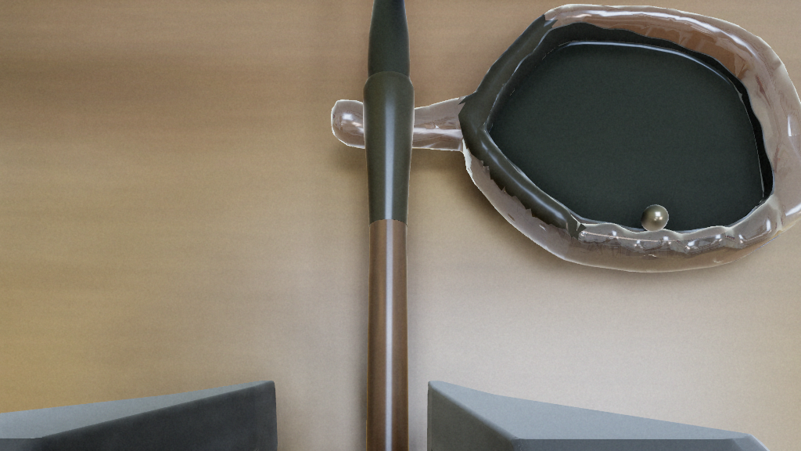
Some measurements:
1. Still short of the brush after the jaws advance 0.6 inches straight ahead? Return JSON.
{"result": true}
2. In the left-right direction, how far is the dish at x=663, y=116 from the fingers (inches)? Return JSON. Positive means right.
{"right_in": 2.8}
3. does the gripper's pointing line pass within 0.7 inches of the brush
Return JSON.
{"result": false}
4. Measure the gap from the fingertips to pixel x=717, y=173. In inches, please. Return JSON.
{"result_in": 3.9}
5. Side of pixel x=157, y=312 with respect to the end effector: left or right? Return JSON.
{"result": "left"}
6. Would the gripper still be short of the dish after advancing 4 inches in the direction it points? Return JSON.
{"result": false}
7. would 2 inches of forward travel leave the gripper short of pixel x=157, y=312
Return JSON.
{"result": false}
